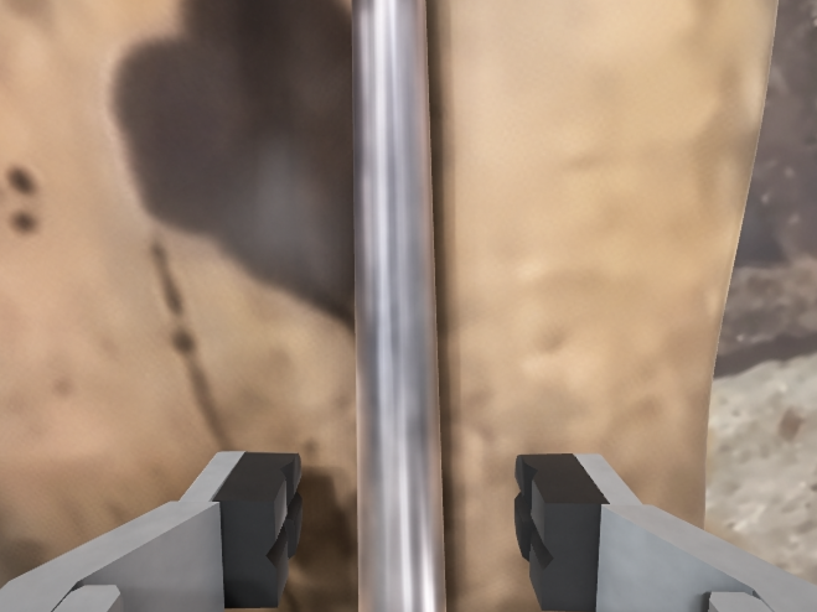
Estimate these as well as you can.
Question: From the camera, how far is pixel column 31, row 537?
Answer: Approximately 0.101 m.

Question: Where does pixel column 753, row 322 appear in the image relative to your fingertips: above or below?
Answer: Pixel column 753, row 322 appears above the fingertips in the image.

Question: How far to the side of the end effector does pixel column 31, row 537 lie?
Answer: Should be 0.084 m to the left.

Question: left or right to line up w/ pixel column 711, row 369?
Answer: Right, that's it.

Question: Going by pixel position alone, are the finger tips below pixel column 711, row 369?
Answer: Yes.

